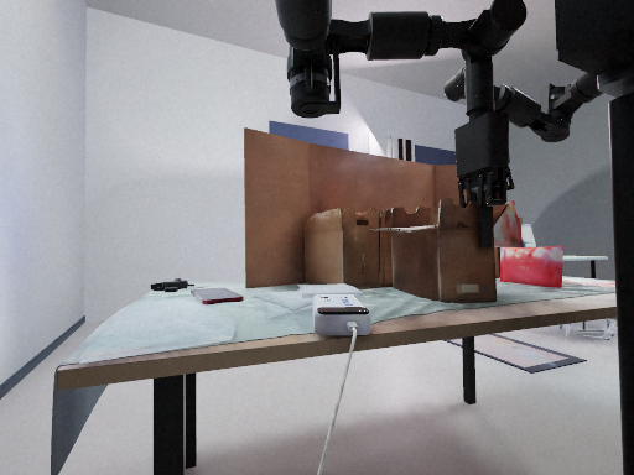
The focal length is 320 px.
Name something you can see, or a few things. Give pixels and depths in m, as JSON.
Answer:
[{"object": "black tripod clamp", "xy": [169, 287], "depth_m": 0.785}, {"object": "smartphone", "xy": [211, 297], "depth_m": 0.626}, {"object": "red packets", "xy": [523, 270], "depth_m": 0.818}, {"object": "brown cardboard box", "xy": [431, 251], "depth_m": 0.597}, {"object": "white power bank", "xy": [326, 318], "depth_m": 0.374}, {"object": "white textured sheet", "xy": [333, 288], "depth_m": 0.560}]

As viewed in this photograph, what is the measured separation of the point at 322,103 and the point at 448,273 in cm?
36.6

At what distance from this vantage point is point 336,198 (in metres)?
1.013

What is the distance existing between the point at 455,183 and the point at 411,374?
929mm

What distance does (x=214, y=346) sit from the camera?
0.346 meters

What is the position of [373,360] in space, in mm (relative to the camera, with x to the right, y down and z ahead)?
(307, 671, 1745)

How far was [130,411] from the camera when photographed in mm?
1233

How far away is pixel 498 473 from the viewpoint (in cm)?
87.5

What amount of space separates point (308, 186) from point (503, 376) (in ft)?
4.377

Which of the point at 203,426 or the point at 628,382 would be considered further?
the point at 203,426

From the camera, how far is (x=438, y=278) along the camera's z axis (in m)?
0.573

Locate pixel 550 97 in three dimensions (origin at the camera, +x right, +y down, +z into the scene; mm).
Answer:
(660, -398, 906)

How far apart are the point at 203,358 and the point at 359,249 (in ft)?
1.655

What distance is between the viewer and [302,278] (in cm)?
92.4

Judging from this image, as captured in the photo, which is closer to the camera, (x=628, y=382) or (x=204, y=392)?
(x=628, y=382)

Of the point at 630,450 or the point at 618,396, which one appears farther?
the point at 618,396

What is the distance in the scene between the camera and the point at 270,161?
0.881m

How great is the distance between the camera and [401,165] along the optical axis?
1169mm
